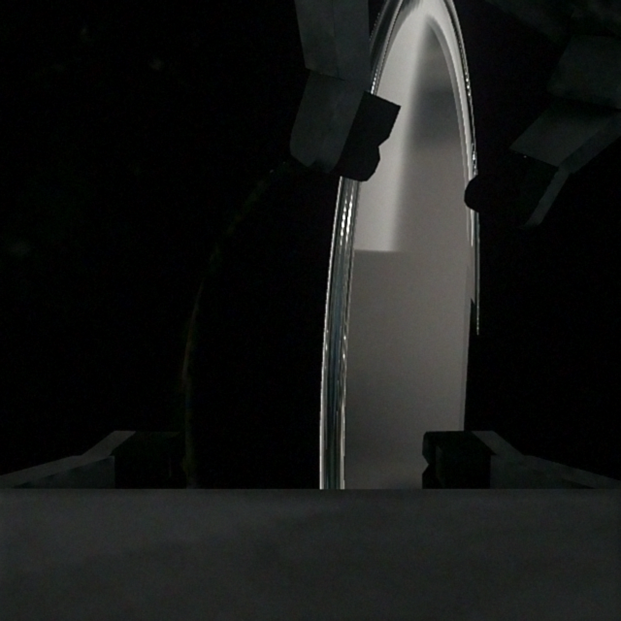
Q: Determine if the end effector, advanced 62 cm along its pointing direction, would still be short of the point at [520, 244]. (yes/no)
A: no
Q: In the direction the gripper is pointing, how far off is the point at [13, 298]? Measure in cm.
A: 2.5 cm
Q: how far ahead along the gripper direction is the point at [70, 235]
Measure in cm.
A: 4.0 cm
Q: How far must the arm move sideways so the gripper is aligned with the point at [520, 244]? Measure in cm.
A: right: 20.6 cm
